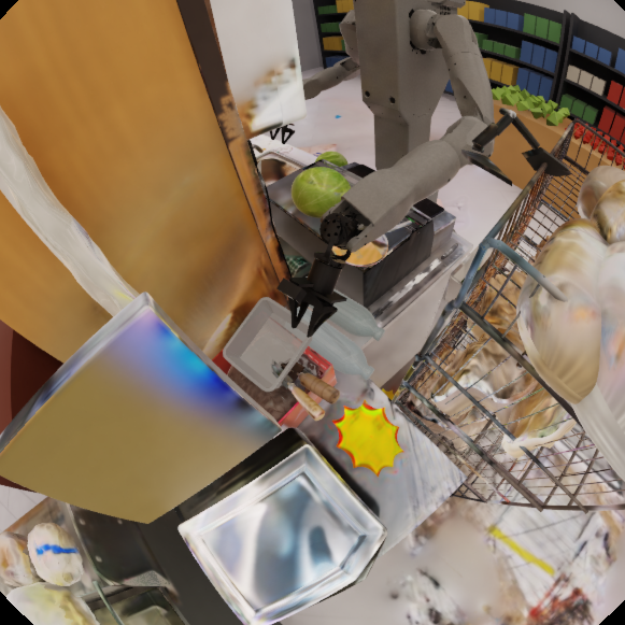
From where the camera is, is the metal wire basket at column 549, row 165 the more distant one compared to the yellow starburst price tag at column 372, row 440?
(A) No (B) Yes
A

From this vantage point, how far off is the grey tub at column 256, row 332?
(A) 712 millimeters (B) 376 millimeters
A

What's the depth of the scale pan at column 326, row 530 in this frame?
(A) 446 millimeters (B) 752 millimeters (C) 264 millimeters
A

